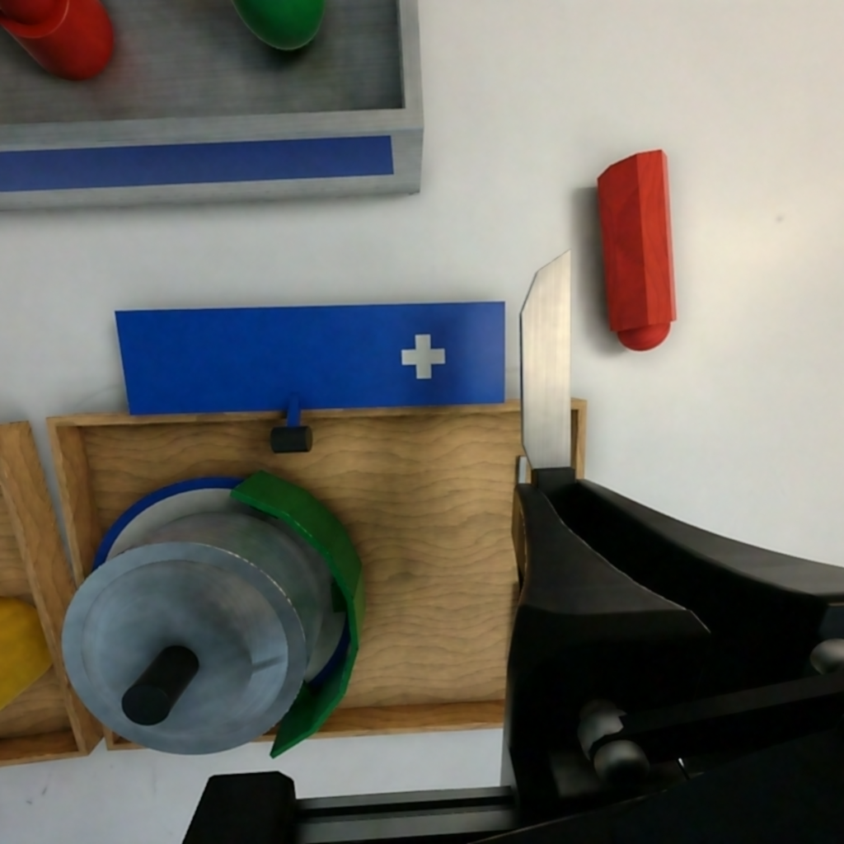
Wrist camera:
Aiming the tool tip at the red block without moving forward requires 1.7 inches right and 3.6 inches up.
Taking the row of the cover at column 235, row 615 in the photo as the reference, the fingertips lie above it.
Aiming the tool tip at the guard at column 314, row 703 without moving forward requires 3.6 inches left and 4.7 inches down.
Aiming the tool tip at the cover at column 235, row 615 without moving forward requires 4.4 inches left and 1.9 inches down.
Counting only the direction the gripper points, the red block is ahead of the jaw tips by 2.4 inches.
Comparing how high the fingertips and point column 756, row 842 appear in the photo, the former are higher.
